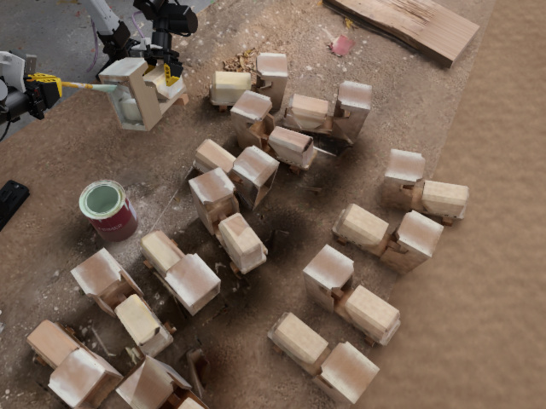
Which lies at a shorter distance from the camera: the point at (324,132) or the unpainted wooden toy vehicle seen at (134,313)? unpainted wooden toy vehicle seen at (134,313)
How far from the camera would you say the point at (252,152) is? (in millimetres) 1276
which of the point at (70,342) and the point at (309,133) does the camera see from farther away point at (309,133)
How far away does the paintbrush seen at (111,88) sit from the point where this was shot? (in millimetres) 1179
distance camera the point at (137,322)
(in millimetres) 1120
Guess how far the point at (419,170) is from the lens. (in millimetres) 1251
how far away is the point at (309,133) from the unpainted wooden toy vehicle seen at (134,313)
(in millimetres) 764
How far do you reckon the point at (70,342) is from the paintbrush seen at (111,88)? (in millimetres) 629
